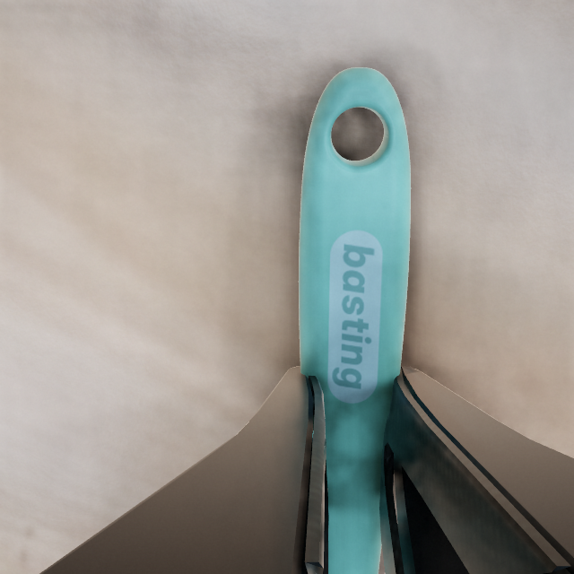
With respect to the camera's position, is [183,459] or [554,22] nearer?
[554,22]

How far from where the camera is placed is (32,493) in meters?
0.11

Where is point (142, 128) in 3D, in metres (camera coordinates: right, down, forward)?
(-0.020, -0.022, 0.093)

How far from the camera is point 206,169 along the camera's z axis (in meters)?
0.10

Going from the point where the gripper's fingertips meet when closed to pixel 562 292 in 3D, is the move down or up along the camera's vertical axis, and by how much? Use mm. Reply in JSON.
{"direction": "up", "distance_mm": 17}

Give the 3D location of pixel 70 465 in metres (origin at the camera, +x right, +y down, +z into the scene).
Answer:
(-0.036, 0.030, 0.112)

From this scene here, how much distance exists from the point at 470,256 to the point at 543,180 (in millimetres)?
15

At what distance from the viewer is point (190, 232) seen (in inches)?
3.86

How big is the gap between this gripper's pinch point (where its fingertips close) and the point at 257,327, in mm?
18

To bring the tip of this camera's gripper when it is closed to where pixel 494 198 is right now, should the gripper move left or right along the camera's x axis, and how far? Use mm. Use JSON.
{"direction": "right", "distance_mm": 20}

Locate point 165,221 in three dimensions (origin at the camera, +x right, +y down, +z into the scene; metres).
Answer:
(-0.018, -0.009, 0.098)

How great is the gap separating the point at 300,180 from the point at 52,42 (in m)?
0.04

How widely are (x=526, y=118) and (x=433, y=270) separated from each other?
0.03m

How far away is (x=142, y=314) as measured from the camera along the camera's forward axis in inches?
4.03

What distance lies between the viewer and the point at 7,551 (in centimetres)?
11.8

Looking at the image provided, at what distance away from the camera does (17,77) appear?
0.09 m

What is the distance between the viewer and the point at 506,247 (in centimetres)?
9.9

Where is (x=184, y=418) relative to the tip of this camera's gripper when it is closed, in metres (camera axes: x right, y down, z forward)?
(-0.026, 0.003, 0.006)

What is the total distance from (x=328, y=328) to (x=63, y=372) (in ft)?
0.14

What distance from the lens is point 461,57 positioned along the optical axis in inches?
3.54

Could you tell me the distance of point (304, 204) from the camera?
0.289 ft

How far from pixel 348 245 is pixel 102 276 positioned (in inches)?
1.49

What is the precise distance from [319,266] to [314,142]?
1.6 centimetres

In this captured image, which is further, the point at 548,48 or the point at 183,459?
the point at 183,459
